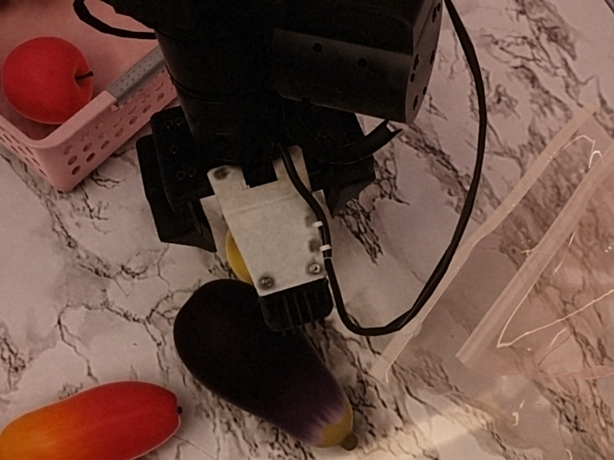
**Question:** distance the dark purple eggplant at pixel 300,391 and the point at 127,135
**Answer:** Around 24.8cm

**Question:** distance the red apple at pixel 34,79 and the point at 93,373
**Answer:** Around 21.3cm

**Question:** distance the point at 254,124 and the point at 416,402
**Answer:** Around 24.9cm

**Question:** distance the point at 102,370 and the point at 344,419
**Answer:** Around 17.0cm

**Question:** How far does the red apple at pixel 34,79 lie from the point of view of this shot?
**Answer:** Around 50.3cm

